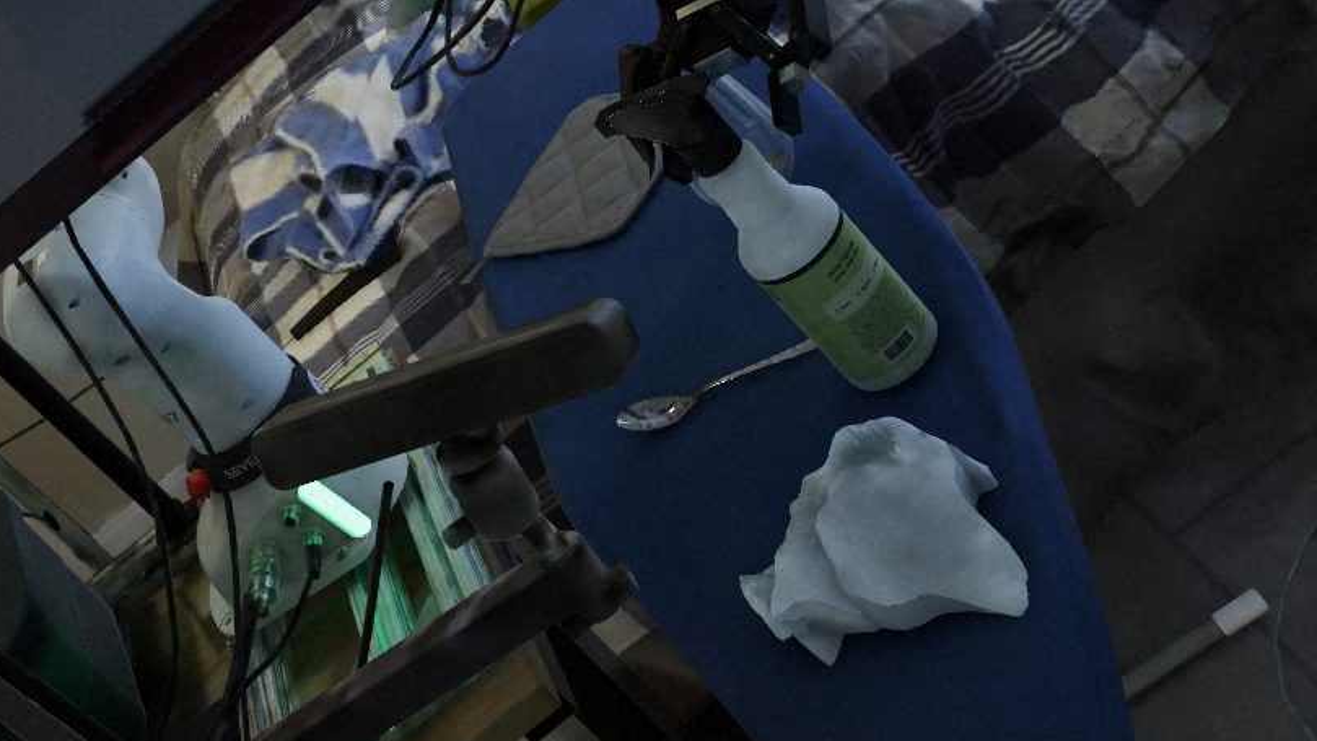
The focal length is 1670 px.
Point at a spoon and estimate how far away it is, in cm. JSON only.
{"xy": [656, 414], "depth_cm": 120.3}
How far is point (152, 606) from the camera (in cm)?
170.7
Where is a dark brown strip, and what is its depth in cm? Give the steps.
Position in the image: (310, 318)
Endpoints: (290, 333), (398, 247)
Apparent size = sqrt((398 - 290)^2 + (333 - 247)^2) = 138 px
Physical size: about 17.9 cm
Distance = focal length * physical size / apparent size = 1670 * 17.9 / 138 = 216.6 cm
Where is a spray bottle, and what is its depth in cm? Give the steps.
Position in the image: (837, 298)
Endpoints: (776, 301), (858, 229)
Apparent size = sqrt((858 - 776)^2 + (301 - 229)^2) = 109 px
Physical size: about 6.6 cm
Distance = focal length * physical size / apparent size = 1670 * 6.6 / 109 = 101.1 cm
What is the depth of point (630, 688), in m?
1.628
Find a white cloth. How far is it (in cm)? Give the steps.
Position in the image: (912, 556)
Endpoints: (844, 428), (896, 630)
Apparent size = sqrt((896 - 844)^2 + (630 - 428)^2) = 209 px
Physical size: about 11.6 cm
Distance = focal length * physical size / apparent size = 1670 * 11.6 / 209 = 92.7 cm
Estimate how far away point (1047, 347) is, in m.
2.009
